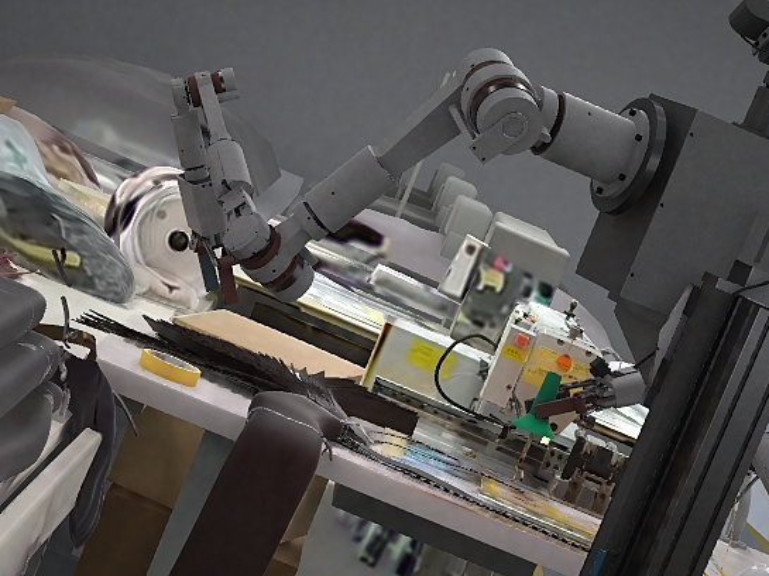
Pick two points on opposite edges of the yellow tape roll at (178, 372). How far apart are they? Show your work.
Real size ≈ 9.1 cm
Opposite edges: (141, 356), (198, 379)
Apparent size = sqrt((198 - 141)^2 + (379 - 356)^2) = 61 px
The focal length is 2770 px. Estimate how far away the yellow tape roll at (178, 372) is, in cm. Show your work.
Depth = focal length * real size / apparent size = 2770 * 9.1 / 61 = 413.2 cm
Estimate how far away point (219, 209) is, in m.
4.075
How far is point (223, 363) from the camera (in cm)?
438.0
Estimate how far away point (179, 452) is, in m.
4.955
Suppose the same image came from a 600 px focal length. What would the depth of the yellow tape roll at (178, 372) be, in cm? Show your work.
Depth = focal length * real size / apparent size = 600 * 9.1 / 61 = 89.5 cm
